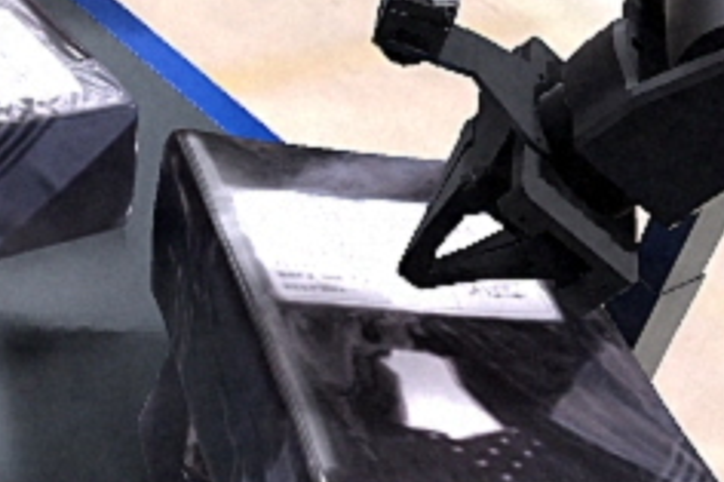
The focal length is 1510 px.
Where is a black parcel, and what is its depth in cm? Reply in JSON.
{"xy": [535, 452], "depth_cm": 70.4}
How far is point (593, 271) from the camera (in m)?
0.575
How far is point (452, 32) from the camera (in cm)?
56.8
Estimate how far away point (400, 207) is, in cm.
83.5
